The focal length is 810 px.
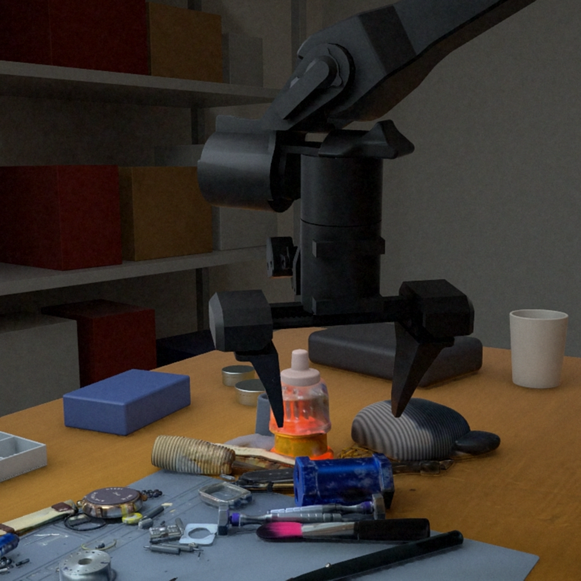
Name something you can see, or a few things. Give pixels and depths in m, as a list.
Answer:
- striped rounded pouch (431, 436): 0.715 m
- cup (549, 332): 0.944 m
- blue box (139, 400): 0.821 m

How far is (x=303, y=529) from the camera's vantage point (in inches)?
22.52

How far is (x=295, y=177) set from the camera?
1.896 feet

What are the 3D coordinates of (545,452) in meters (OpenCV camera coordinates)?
(0.236, 0.150, 0.750)

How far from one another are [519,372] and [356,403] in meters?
0.21

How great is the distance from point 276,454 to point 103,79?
1229 mm

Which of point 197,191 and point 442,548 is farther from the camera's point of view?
point 197,191

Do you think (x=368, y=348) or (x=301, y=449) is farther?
(x=368, y=348)

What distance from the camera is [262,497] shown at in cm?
65.1

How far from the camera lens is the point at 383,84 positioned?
0.51 m

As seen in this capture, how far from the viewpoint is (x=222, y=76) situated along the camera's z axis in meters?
2.05

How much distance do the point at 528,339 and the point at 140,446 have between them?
1.533 ft

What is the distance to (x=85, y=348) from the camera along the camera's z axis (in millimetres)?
1881

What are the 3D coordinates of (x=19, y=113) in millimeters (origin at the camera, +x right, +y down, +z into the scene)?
(-679, -444, 2028)

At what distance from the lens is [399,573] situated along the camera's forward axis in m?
0.53

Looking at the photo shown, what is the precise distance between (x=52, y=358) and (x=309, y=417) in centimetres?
120.1

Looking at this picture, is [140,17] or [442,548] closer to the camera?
[442,548]

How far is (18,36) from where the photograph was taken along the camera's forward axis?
1695 millimetres
